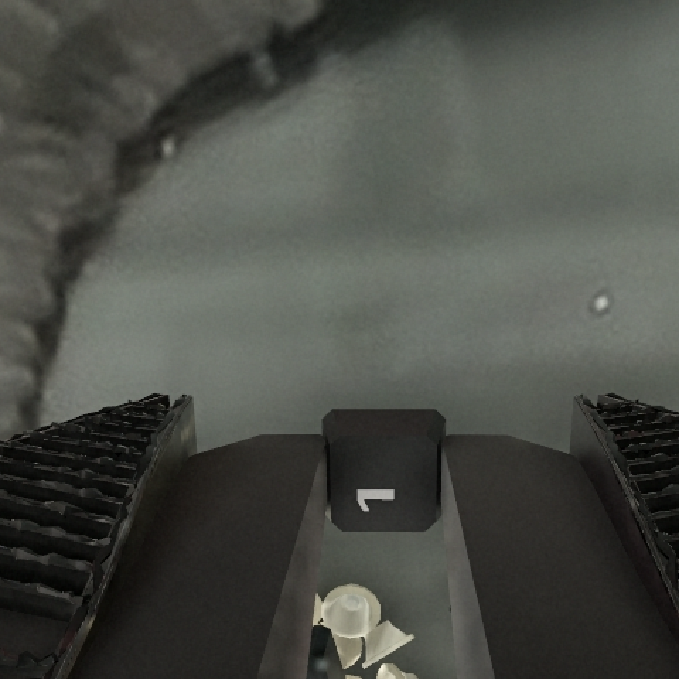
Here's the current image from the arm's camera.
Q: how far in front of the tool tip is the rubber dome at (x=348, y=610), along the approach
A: 0.034m.
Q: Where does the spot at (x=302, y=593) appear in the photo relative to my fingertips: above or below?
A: Below.
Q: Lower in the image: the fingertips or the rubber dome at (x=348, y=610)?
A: The rubber dome at (x=348, y=610).
